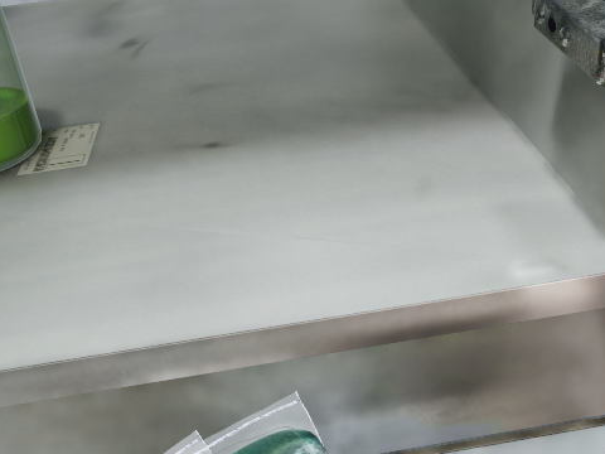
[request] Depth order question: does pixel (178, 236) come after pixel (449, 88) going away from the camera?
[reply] No.
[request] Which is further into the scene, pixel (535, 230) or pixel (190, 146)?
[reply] pixel (190, 146)
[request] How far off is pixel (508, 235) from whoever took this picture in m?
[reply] 0.330
